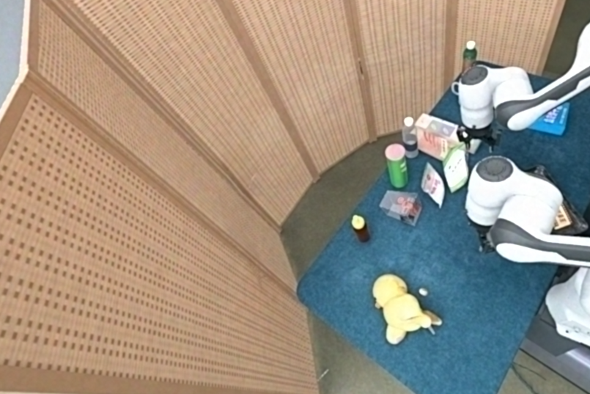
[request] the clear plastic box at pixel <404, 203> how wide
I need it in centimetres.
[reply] Around 15.0 cm across.
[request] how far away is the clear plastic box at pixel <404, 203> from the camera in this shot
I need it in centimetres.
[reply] 130.4 cm or so.
